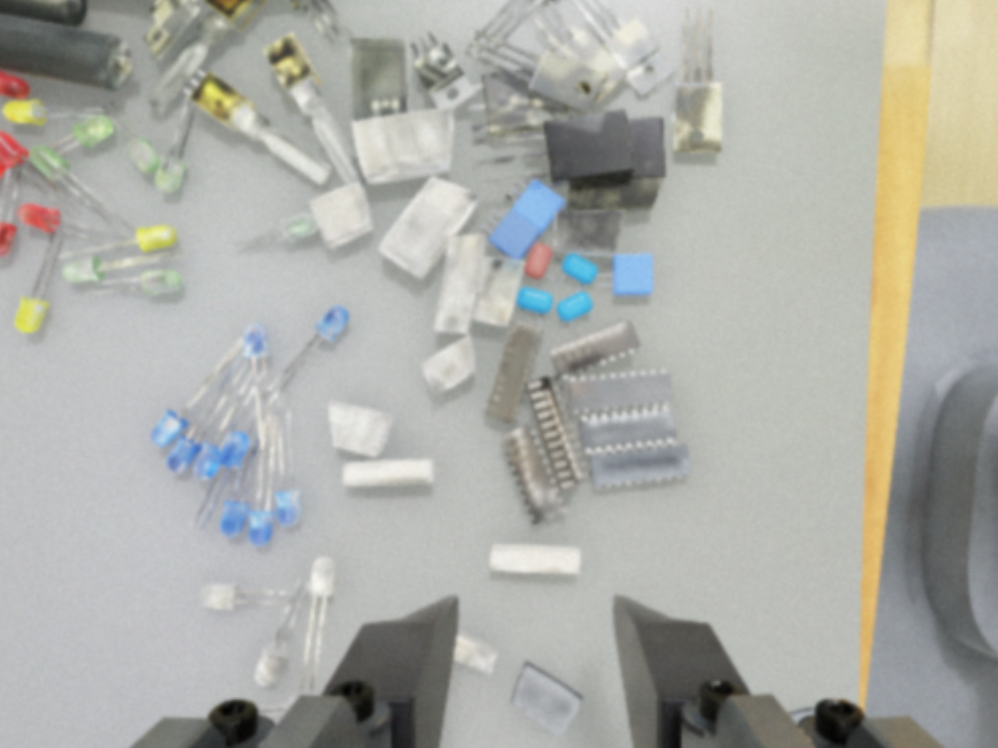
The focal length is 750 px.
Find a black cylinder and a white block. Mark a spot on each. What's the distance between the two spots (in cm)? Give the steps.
Black cylinder: at (89, 65), depth ≈ 18.7 cm
White block: at (547, 563), depth ≈ 18.3 cm
Difference in the image plane ≈ 16.7 cm
Depth difference = 18.7 − 18.3 = 0.4 cm
Total distance = √(difference in the image plane² + depth difference²) = √(16.7² + 0.4²) = 16.7 cm
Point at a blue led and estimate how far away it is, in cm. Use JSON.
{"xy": [337, 317], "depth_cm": 18.9}
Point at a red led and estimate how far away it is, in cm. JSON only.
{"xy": [3, 85], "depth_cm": 19.4}
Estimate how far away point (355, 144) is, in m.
0.190
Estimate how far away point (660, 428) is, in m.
0.189
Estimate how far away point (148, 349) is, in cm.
19.4
